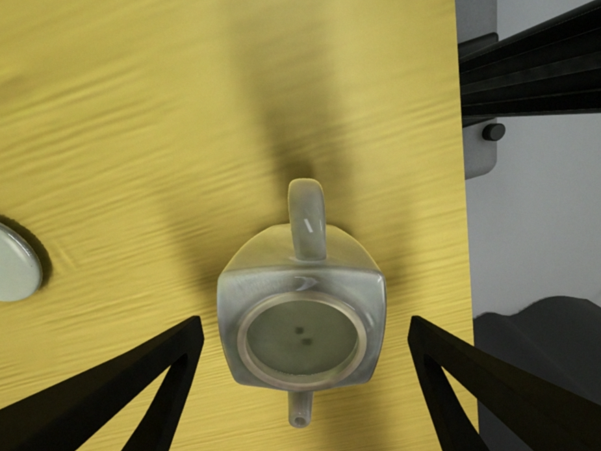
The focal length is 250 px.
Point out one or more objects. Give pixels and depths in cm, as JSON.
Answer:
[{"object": "teapot", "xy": [303, 309], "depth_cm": 14.8}]

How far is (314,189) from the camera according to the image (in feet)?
0.277

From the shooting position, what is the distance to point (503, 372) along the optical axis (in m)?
0.060

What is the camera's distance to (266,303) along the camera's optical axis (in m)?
0.086

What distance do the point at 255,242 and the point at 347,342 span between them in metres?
0.069

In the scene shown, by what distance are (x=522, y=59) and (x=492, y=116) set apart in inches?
3.53

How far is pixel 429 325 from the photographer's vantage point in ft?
0.300

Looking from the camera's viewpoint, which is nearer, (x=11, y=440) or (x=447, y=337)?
(x=11, y=440)

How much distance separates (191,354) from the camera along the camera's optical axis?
0.322 ft

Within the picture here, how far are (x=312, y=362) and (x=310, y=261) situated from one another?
0.059m

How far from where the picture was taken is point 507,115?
0.370 metres

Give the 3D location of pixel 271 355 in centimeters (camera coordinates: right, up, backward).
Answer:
(-1.3, -6.3, -12.1)

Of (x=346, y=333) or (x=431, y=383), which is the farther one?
(x=346, y=333)

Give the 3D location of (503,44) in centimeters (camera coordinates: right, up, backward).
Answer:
(27.8, 24.5, -34.9)

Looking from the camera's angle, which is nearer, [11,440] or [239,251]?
[11,440]

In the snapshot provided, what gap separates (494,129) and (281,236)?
70.7cm

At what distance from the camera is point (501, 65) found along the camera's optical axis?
1.182ft

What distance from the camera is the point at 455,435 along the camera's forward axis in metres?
0.076
